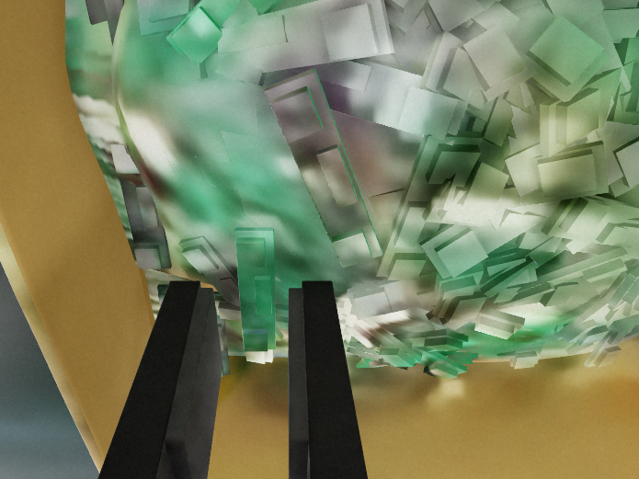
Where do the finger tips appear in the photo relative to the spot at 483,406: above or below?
above

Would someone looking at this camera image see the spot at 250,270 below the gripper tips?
no

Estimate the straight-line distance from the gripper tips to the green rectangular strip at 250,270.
approx. 1.4 centimeters

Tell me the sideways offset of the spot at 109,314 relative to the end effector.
left 4.4 centimeters

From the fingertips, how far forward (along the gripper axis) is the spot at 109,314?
approx. 2.1 centimeters

